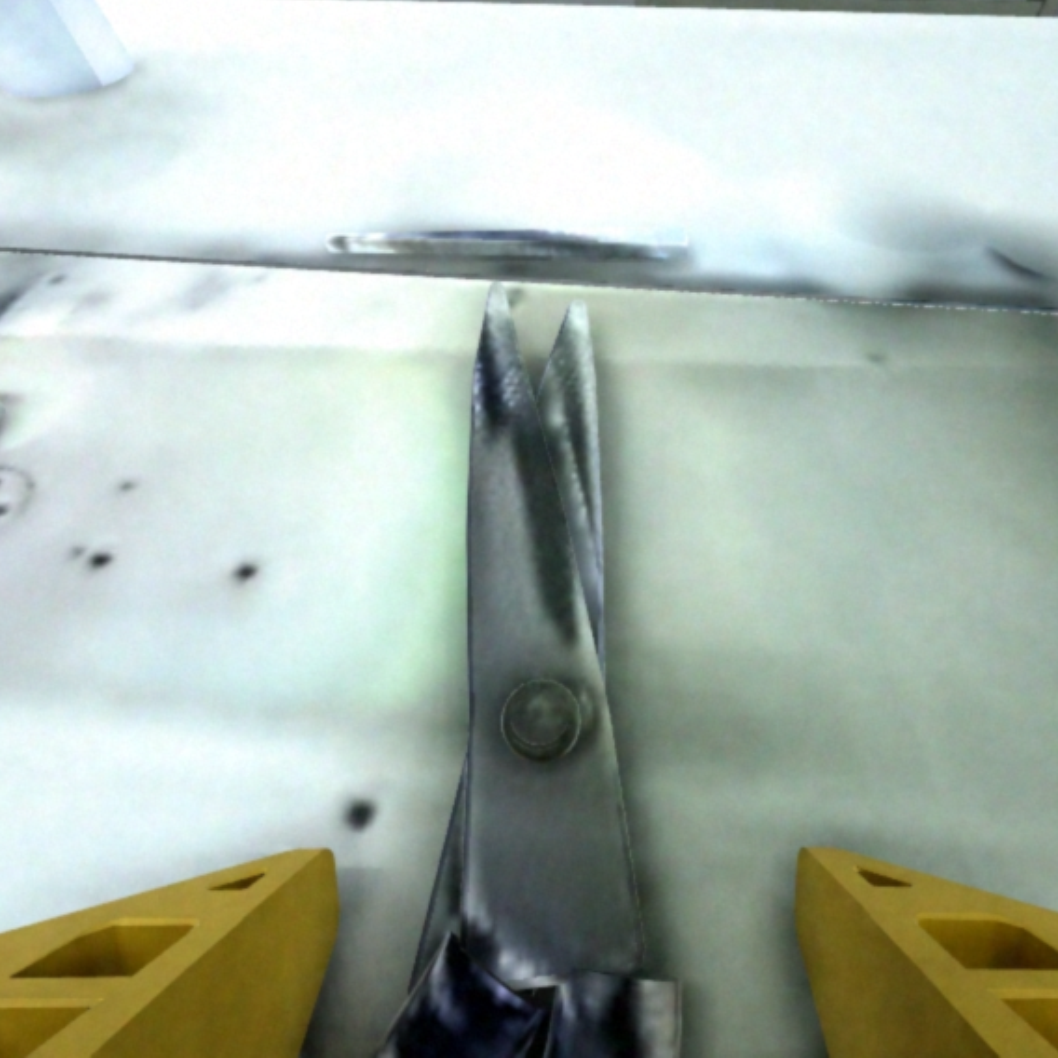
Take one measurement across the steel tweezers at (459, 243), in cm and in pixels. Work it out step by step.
Actual size ≈ 11.7 cm
Edge pixels: (326, 243), (687, 243)
Size in the image = 687 - 326 = 361 px
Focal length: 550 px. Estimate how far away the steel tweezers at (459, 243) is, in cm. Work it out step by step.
Distance from the camera = focal length × actual size / size in the image = 550 × 11.7 / 361 = 17.8 cm
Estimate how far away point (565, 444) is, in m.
0.124
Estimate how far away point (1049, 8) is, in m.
1.192
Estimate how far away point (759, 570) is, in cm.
11.6
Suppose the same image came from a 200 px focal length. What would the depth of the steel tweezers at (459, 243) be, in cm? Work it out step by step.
Distance from the camera = focal length × actual size / size in the image = 200 × 11.7 / 361 = 6.5 cm
